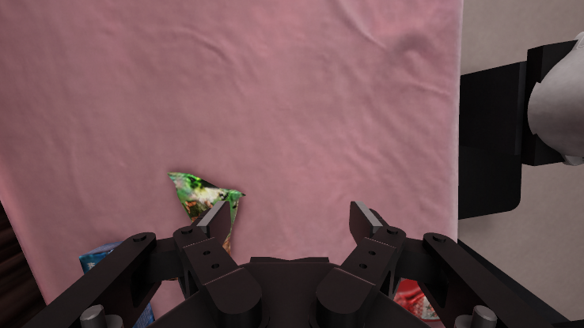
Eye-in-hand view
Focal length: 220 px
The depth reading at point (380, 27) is 12.1 inches.
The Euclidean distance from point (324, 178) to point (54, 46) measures 16.9 inches.
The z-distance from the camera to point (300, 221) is 14.5 inches.
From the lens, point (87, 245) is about 14.7 inches away.
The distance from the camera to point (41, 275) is 15.2 inches.
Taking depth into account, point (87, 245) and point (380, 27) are 22.7 inches apart.
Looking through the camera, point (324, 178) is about 13.9 inches away.
